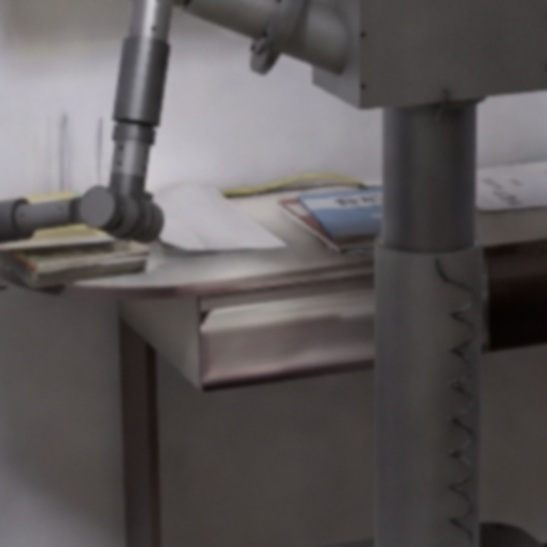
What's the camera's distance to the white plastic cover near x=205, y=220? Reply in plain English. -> About 4.37 metres from the camera.
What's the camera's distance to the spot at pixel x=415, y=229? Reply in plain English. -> About 3.88 metres from the camera.
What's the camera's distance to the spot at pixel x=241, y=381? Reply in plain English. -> About 4.18 metres from the camera.
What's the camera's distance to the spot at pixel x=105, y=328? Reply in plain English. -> About 4.55 metres from the camera.
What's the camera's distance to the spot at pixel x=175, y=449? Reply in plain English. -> About 4.66 metres from the camera.
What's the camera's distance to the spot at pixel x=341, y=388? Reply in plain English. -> About 4.75 metres from the camera.
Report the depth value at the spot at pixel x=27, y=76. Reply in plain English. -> Its depth is about 4.38 metres.
